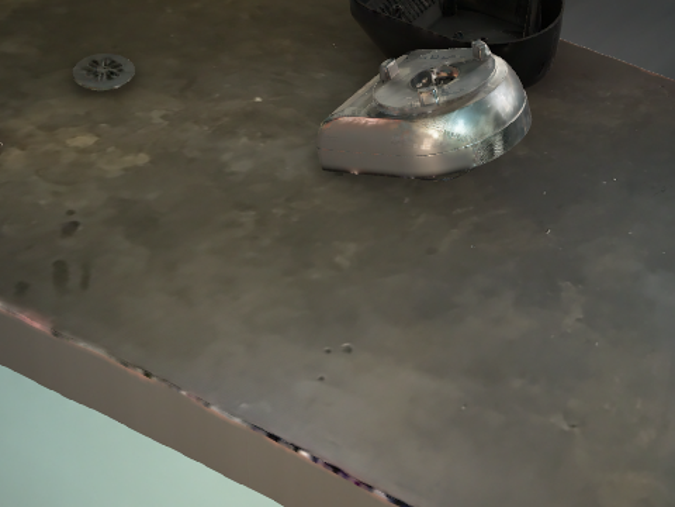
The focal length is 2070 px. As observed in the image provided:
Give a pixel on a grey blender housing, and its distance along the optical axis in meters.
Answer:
(453, 103), 1.752 meters

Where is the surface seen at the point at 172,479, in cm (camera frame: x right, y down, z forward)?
(-15.4, 21.0, 192.6)

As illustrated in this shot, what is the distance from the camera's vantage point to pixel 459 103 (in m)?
1.751

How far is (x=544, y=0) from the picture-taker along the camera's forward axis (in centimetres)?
198.1

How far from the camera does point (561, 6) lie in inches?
76.43

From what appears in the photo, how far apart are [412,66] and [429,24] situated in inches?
7.65

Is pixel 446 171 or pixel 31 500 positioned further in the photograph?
pixel 31 500

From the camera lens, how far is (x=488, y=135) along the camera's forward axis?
175.5 cm

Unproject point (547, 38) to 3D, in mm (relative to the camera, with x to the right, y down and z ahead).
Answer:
(194, -198, 1906)

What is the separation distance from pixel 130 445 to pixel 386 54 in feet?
1.443

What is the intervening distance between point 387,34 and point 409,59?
0.252 feet

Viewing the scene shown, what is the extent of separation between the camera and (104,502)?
2019mm

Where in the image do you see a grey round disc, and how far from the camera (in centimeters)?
[85,75], 194.5 centimeters

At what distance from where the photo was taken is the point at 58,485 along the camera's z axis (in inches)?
80.88

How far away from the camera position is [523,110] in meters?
1.785

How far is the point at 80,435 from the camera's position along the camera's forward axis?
197.9 cm

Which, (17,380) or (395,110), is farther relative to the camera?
(17,380)

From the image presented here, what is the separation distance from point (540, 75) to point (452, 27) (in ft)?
0.410
